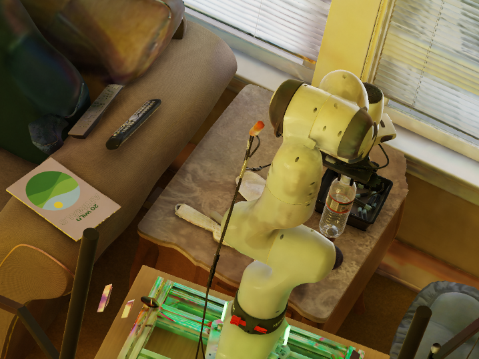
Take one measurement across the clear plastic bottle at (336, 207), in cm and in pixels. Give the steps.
Physical span ≈ 6.2 cm
Edges: (324, 204), (349, 212)
Span in the image = √((349 − 324)² + (212 − 204)²) = 26 px
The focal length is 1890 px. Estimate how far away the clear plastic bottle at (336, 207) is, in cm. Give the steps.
Distance from the camera = focal length × physical span ÷ span in the image = 1890 × 6.2 ÷ 26 = 450.7 cm
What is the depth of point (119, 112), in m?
4.738
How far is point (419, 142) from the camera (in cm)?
514.9
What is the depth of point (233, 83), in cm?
528.0
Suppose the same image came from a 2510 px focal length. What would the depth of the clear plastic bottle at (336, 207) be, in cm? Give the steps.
Distance from the camera = focal length × physical span ÷ span in the image = 2510 × 6.2 ÷ 26 = 598.5 cm
